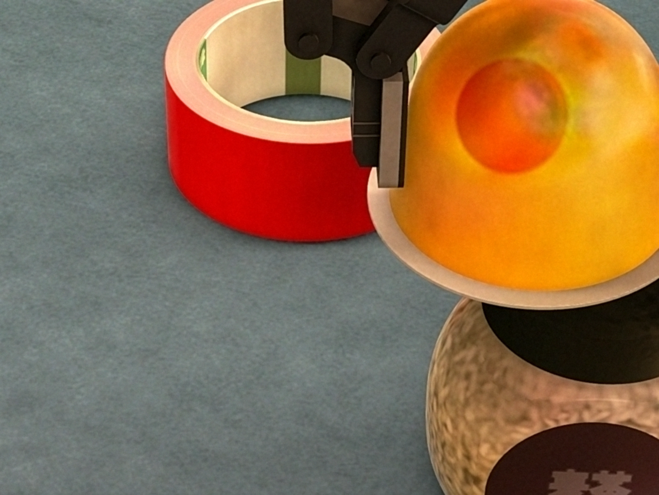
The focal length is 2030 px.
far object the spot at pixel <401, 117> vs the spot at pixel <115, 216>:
The spot at pixel <115, 216>
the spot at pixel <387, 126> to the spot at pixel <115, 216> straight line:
24.4 cm
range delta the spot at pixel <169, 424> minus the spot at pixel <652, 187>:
13.8 cm
